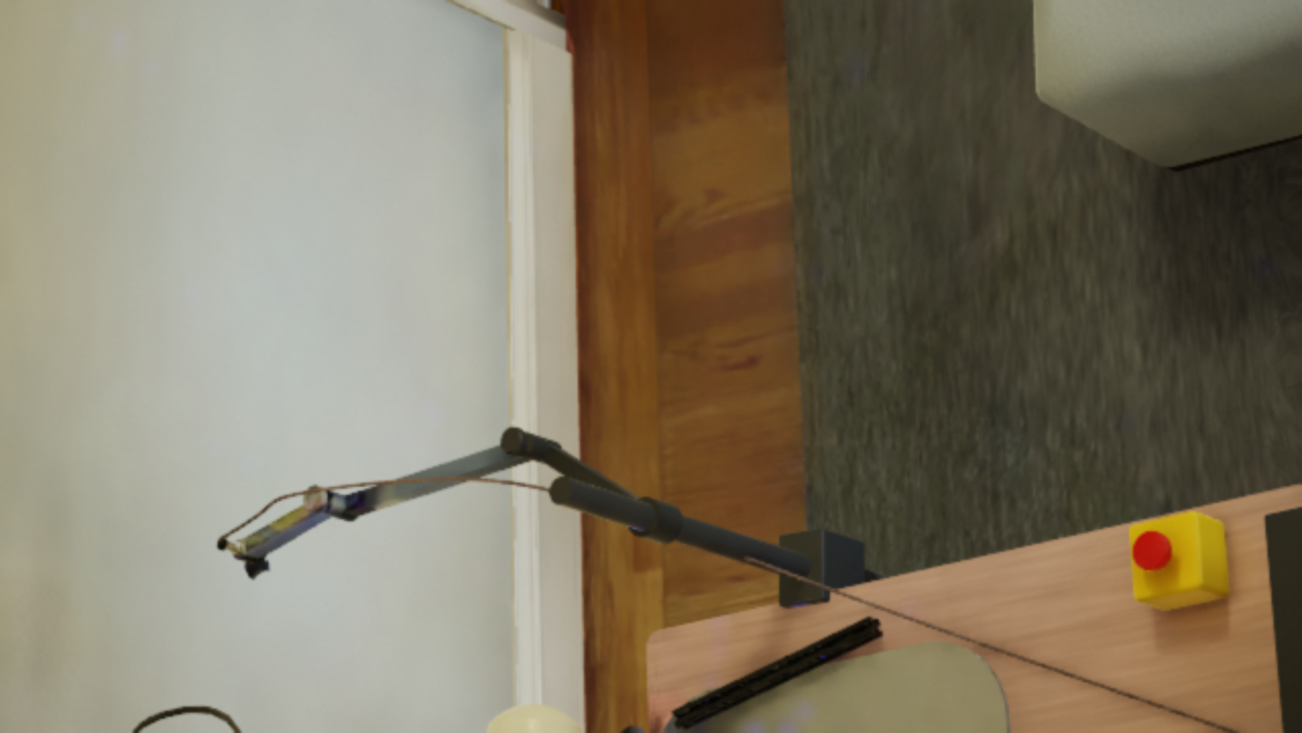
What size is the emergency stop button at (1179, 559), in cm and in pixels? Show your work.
True span: about 9.5 cm
Edges: (1131, 564), (1226, 556)
Apparent span = sqrt((1226 - 1131)^2 + (564 - 556)^2) = 95 px
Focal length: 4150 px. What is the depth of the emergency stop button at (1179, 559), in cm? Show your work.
Distance from the camera = focal length * true span / apparent span = 4150 * 9.5 / 95 = 415.0 cm
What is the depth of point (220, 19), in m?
5.357
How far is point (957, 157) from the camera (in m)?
5.472
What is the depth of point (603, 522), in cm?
571.0
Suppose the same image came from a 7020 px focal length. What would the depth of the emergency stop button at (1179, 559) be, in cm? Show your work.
Distance from the camera = focal length * true span / apparent span = 7020 * 9.5 / 95 = 702.0 cm
